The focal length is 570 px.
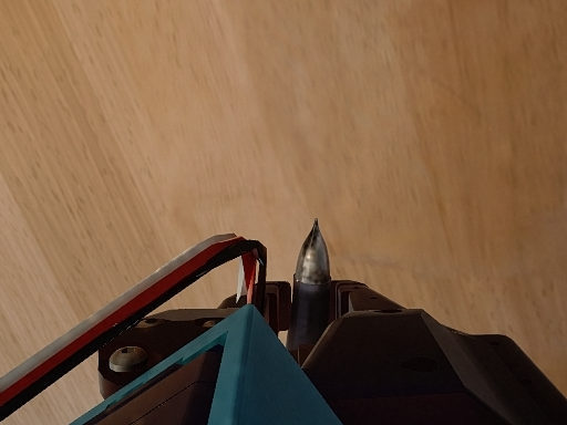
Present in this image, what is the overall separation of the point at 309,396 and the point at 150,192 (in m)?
0.220

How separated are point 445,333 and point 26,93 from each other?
234 millimetres

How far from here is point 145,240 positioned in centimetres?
27.3

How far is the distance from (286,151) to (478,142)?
7.7 centimetres

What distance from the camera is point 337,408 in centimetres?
6.4

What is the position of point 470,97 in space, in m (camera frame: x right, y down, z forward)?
(0.071, -0.043, 0.216)

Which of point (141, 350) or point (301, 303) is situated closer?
point (141, 350)

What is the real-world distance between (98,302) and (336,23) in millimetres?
181

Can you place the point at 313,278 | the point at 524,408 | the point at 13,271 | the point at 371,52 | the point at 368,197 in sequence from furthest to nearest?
the point at 13,271
the point at 368,197
the point at 371,52
the point at 313,278
the point at 524,408

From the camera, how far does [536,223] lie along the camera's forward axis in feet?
0.744

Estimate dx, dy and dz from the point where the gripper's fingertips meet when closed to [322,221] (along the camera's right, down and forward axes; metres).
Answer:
(0.018, -0.020, 0.082)

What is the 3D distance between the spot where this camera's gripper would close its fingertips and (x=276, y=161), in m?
0.090

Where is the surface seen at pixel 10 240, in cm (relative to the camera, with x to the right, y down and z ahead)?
(-13.9, 1.4, 29.2)

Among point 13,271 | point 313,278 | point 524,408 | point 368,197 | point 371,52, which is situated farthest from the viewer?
point 13,271

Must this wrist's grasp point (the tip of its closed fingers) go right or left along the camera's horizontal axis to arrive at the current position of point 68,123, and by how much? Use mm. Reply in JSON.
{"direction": "left", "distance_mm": 98}

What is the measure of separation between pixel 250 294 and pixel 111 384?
0.072 feet

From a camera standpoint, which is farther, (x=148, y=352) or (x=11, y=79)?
(x=11, y=79)

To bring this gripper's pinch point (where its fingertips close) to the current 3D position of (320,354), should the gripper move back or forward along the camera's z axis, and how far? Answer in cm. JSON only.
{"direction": "back", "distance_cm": 9.1}

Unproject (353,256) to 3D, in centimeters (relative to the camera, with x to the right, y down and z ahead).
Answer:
(3.1, 1.9, 25.0)

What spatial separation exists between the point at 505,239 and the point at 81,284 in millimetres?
204

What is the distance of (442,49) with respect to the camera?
21.2cm

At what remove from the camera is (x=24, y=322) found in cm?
31.0

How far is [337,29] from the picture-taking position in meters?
0.218

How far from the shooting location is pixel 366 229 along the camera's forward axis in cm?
24.4

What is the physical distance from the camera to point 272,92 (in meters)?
0.233

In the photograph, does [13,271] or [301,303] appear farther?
[13,271]

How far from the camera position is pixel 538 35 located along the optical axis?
20.3 cm
